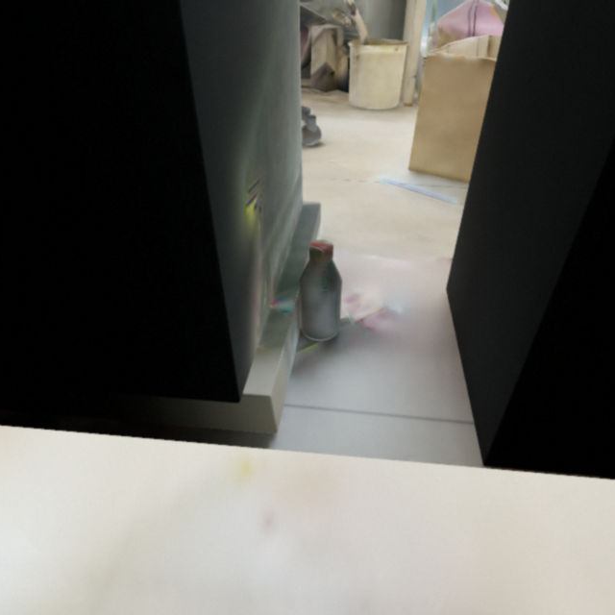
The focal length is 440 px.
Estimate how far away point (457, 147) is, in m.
0.976
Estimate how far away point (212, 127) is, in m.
0.286
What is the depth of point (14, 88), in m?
0.255
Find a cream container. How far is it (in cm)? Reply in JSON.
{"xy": [368, 90], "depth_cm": 149.9}
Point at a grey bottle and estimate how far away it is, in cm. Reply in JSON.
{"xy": [313, 288], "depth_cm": 51.6}
